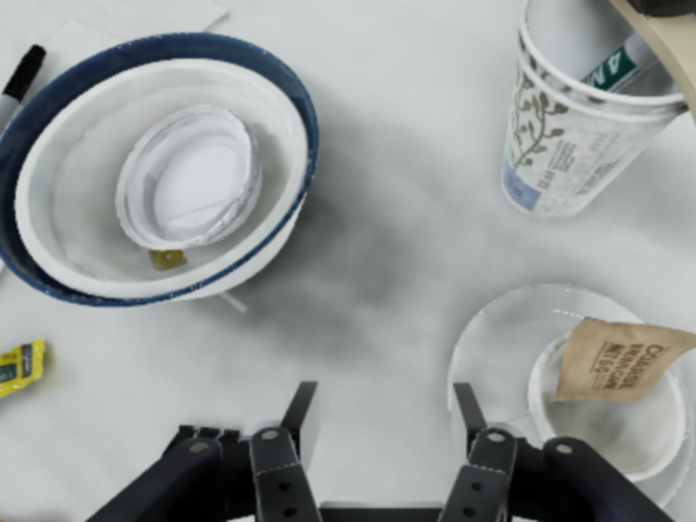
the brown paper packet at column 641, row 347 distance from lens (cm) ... 16
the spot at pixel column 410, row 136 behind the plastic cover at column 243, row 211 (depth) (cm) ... 5
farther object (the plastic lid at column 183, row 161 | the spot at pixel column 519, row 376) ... plastic lid at column 183, row 161
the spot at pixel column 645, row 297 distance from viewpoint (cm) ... 25
